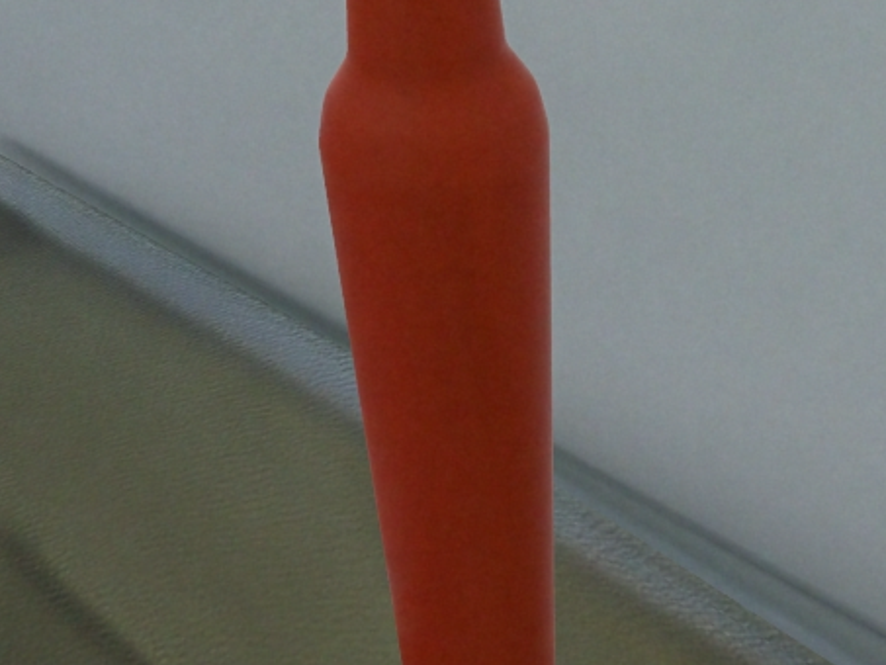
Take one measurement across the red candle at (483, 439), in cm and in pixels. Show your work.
Physical size: about 1.1 cm
Edge pixels: (365, 440), (553, 439)
Size in the image = sqrt((553 - 365)^2 + (440 - 439)^2) = 188 px
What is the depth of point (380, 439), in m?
0.063
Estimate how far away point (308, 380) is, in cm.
35.3
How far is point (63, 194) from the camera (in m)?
0.446
